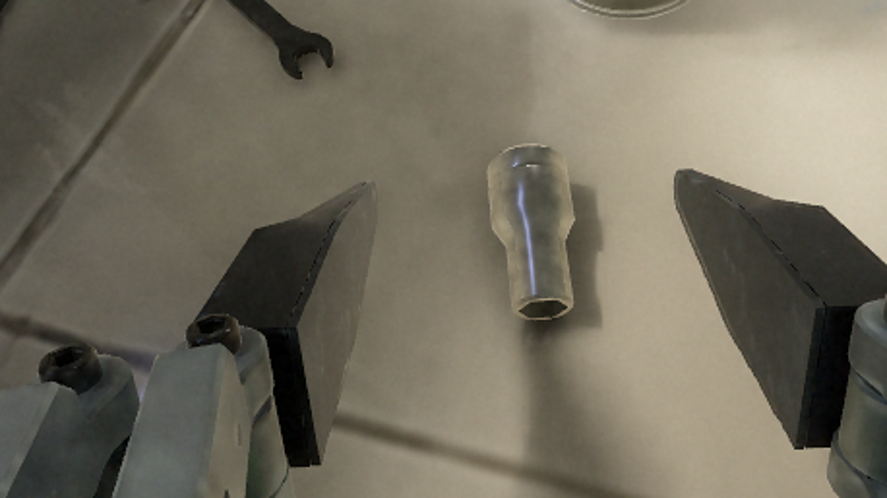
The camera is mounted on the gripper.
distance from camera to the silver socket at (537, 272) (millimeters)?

Roughly 165 millimeters

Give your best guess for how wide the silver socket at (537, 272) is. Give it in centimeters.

Roughly 1.8 centimeters

